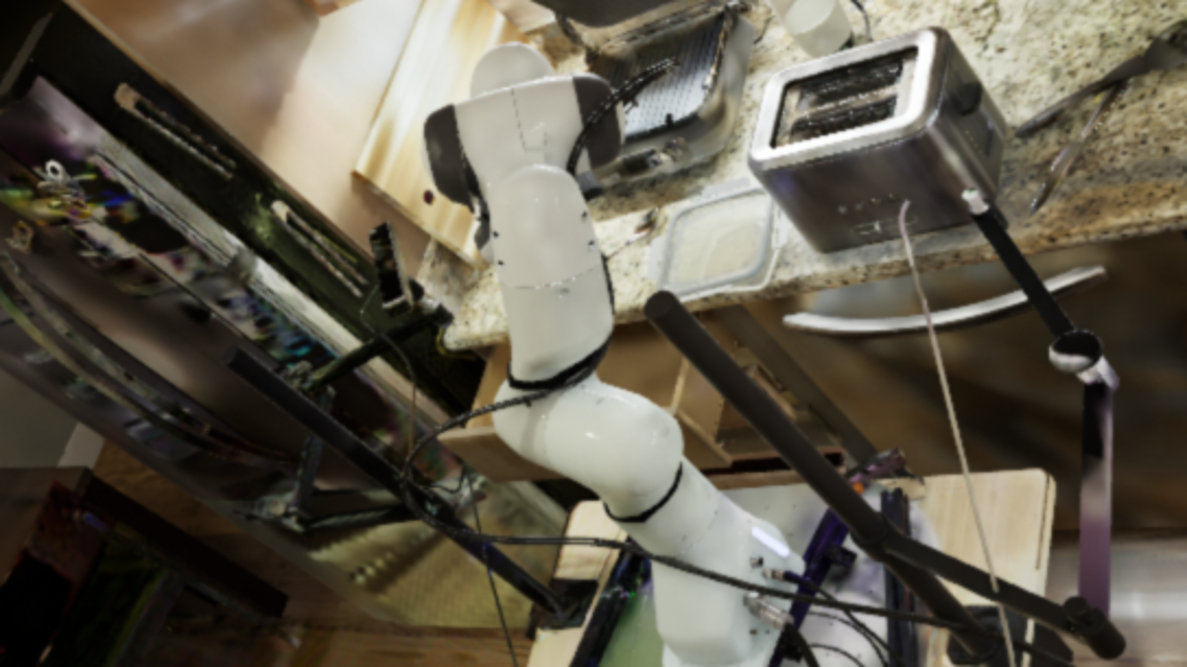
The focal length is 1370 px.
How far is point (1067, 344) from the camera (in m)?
1.209
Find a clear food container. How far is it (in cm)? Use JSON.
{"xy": [746, 246], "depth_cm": 190.2}
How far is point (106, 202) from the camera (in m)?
2.039
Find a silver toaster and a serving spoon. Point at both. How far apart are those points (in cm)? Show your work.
Silver toaster: at (903, 90), depth ≈ 168.2 cm
Serving spoon: at (1179, 38), depth ≈ 167.6 cm
Gap across the image ≈ 34.1 cm
Depth gap = 168.2 - 167.6 = 0.6 cm
Straight-line distance = sqrt(gap across the image^2 + depth gap^2) = sqrt(34.1^2 + 0.6^2) = 34.1 cm
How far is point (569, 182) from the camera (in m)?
1.386
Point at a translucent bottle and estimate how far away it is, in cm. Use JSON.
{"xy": [820, 27], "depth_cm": 201.9}
